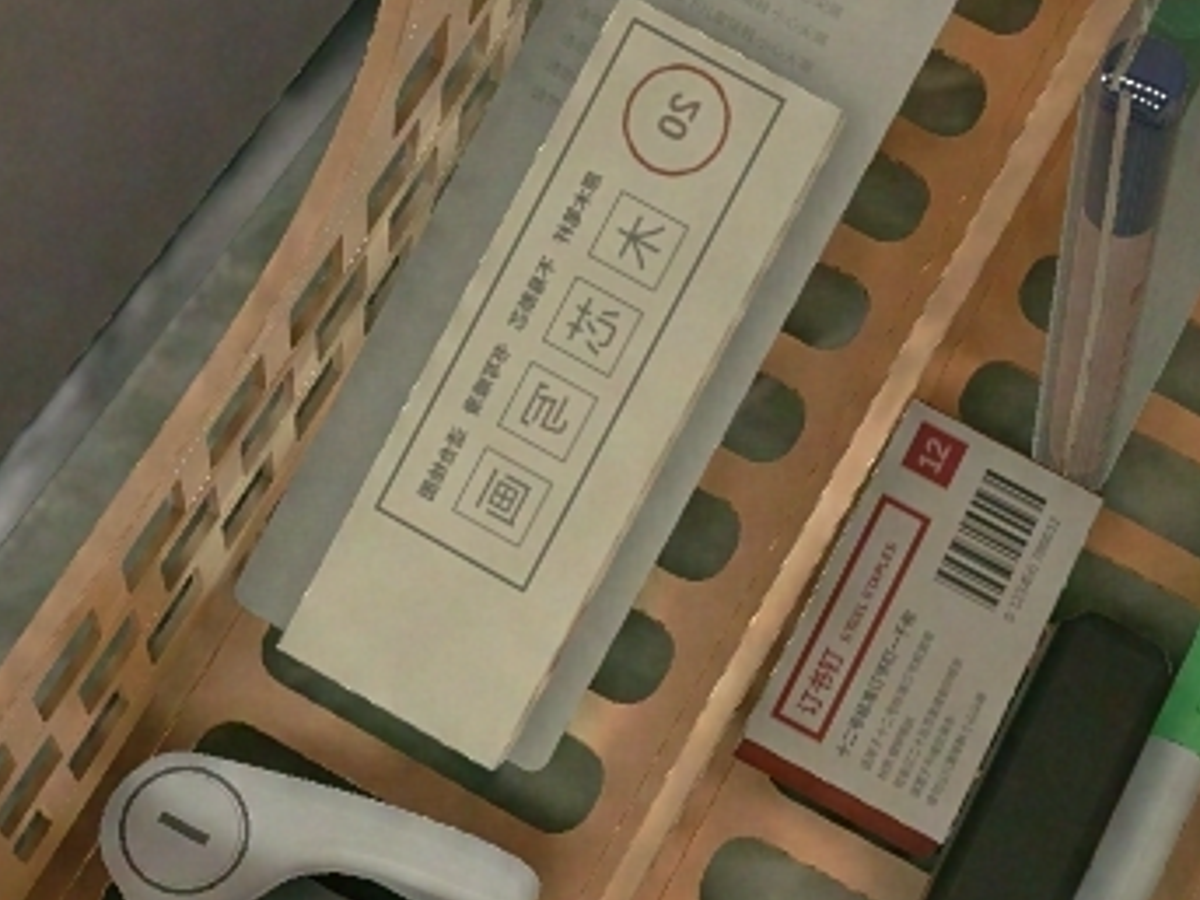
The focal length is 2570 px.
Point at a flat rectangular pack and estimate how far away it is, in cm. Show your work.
Position in the image: (505, 418)
Edge pixels: (386, 710), (736, 52)
Apparent size = sqrt((736 - 386)**2 + (710 - 52)**2) = 745 px
Physical size ~ 11.5 cm
Distance from the camera = focal length * physical size / apparent size = 2570 * 11.5 / 745 = 39.7 cm
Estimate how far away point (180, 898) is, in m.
0.376
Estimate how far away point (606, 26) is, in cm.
39.8
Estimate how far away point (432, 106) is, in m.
0.376
